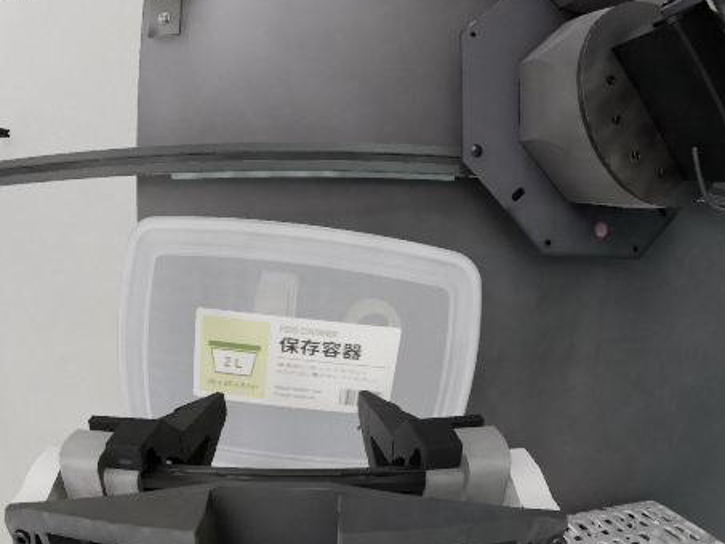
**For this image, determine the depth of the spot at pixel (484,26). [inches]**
11 in

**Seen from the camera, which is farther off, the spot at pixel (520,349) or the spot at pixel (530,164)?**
the spot at pixel (520,349)

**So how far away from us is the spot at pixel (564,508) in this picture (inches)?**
16 in

